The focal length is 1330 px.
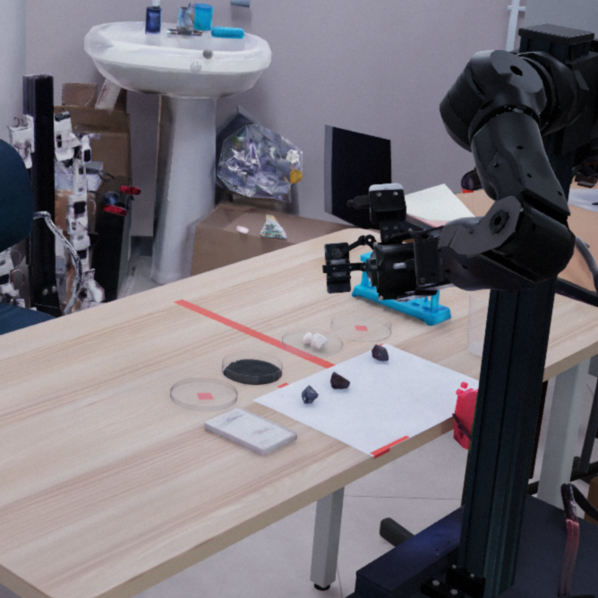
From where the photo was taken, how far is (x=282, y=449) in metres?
1.68

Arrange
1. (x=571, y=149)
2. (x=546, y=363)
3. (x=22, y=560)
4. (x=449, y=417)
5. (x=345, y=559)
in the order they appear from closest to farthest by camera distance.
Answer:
1. (x=22, y=560)
2. (x=571, y=149)
3. (x=449, y=417)
4. (x=546, y=363)
5. (x=345, y=559)

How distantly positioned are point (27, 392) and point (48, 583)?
454 mm

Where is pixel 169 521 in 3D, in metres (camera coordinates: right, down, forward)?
(-0.147, 0.252, 1.505)

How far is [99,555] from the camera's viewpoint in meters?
1.43

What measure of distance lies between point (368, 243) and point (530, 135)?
0.974 ft

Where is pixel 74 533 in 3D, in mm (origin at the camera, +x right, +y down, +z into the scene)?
(-248, 260, 1466)

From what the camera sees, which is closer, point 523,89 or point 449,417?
point 523,89

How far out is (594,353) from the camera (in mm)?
2104

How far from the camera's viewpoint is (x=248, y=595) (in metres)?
2.68

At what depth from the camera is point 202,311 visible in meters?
2.09

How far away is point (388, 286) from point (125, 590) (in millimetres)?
438

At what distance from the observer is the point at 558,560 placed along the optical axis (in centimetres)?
189.7

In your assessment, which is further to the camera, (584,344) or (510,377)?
(584,344)

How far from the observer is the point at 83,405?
1.76m

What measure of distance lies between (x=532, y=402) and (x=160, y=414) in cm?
48.6

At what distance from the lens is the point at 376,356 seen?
1961mm
